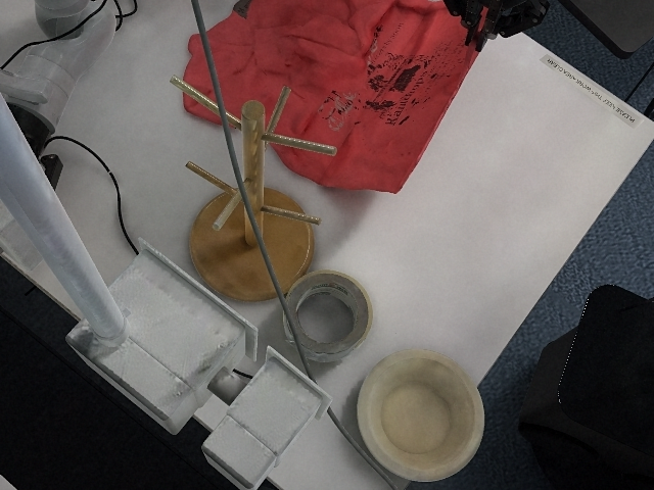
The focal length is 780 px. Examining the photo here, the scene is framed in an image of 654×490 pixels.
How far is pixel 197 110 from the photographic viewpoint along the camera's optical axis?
111.4 cm

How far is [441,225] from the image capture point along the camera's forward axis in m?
1.093

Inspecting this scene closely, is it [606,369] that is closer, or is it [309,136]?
[309,136]

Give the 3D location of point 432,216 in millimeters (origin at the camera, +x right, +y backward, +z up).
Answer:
(148, -1096, 39)

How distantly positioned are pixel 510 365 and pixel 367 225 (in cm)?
85.3

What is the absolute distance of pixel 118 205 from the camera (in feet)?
3.459

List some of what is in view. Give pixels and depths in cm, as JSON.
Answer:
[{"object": "cream bowl", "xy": [422, 409], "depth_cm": 99.8}, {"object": "gray tape roll", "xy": [316, 285], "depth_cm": 97.0}]

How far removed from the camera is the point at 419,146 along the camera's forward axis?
40.39 inches

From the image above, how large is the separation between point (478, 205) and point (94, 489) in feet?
3.384

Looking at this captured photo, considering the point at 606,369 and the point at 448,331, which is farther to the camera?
the point at 606,369

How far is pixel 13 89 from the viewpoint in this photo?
3.239 ft

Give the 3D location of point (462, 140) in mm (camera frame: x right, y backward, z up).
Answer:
(198, -1143, 153)

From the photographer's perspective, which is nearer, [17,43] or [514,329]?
[514,329]

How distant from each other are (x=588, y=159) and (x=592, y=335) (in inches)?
15.75

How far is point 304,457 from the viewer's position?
3.169ft

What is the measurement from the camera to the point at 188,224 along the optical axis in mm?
1060

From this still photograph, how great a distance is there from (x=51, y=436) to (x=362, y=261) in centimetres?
94.0

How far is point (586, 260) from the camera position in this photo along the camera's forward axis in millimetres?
1901
